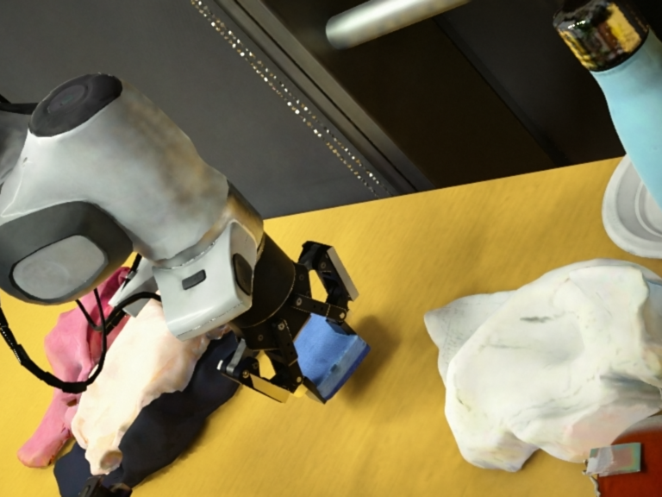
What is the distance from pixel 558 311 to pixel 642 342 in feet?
0.278

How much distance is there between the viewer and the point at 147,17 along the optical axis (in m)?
1.118

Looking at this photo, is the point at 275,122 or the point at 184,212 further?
the point at 275,122

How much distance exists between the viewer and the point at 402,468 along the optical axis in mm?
786

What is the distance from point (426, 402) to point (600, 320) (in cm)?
20.8

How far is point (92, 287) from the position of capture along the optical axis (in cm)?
72.4

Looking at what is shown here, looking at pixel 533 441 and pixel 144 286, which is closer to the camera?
pixel 533 441

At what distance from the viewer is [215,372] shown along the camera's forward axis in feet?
3.440

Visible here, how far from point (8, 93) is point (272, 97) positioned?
0.532 m

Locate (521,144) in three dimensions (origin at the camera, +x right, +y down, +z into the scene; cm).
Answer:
(23.4, -12.8, 122.9)

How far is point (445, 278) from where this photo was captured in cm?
91.9

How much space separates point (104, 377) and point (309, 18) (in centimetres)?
45.3

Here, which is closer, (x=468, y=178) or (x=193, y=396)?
(x=193, y=396)

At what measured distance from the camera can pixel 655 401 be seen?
0.647 metres

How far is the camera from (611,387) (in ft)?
2.106

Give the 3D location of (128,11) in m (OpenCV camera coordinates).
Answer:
(-0.233, -0.272, 1.127)

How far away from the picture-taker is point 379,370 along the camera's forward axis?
35.19 inches
